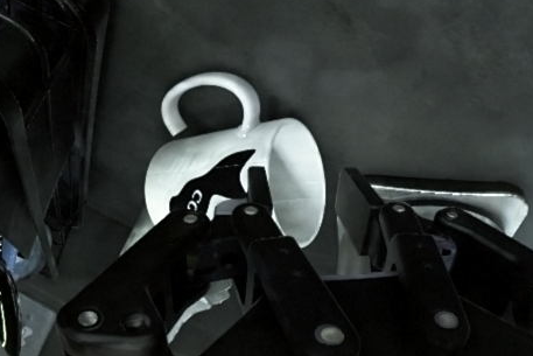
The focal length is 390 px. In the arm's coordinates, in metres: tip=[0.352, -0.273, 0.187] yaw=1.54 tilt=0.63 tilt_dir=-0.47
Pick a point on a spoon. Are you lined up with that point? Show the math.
Spoon: at (6, 313)
Where the gripper would land, going straight down: (330, 56)
Error right in the image ≈ -0.169 m
Error up in the image ≈ -0.120 m
Image right, in the arm's axes = (cos(yaw), sin(yaw)) = (cos(1.54), sin(1.54)) = (0.031, 1.000)
Image up, in the arm's axes = (-sin(yaw), cos(yaw)) = (-1.000, 0.031)
Move = error right · image right + error up · image up = -0.169 · (0.031, 1.000) + (-0.120) · (-1.000, 0.031) = (0.115, -0.173) m
Goal = tip + move = (0.352, -0.273) + (0.115, -0.173) = (0.467, -0.446) m
Distance to move = √(0.115² + (-0.173)²) = 0.208 m
Lined up (within 0.02 m)? 0.208 ≥ 0.02, so no
